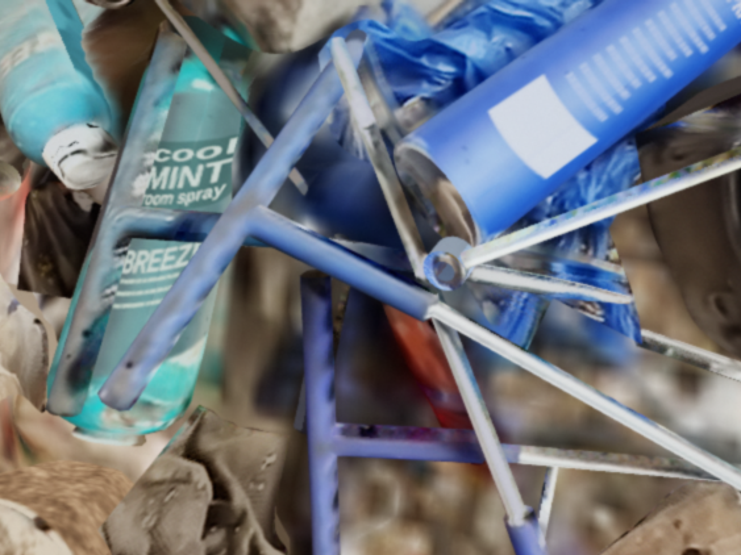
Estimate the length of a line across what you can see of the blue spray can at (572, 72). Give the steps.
True size ~ 5.8 cm
Endpoints: (544, 38), (623, 136)
Apparent size = sqrt((623 - 544)**2 + (136 - 38)**2) = 126 px
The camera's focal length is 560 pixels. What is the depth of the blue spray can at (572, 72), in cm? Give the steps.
Depth = focal length * true size / apparent size = 560 * 5.8 / 126 = 25.8 cm
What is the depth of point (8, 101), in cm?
28.3
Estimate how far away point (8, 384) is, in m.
0.29
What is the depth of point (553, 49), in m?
0.25
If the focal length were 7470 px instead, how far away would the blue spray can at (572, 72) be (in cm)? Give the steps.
Depth = focal length * true size / apparent size = 7470 * 5.8 / 126 = 343.9 cm
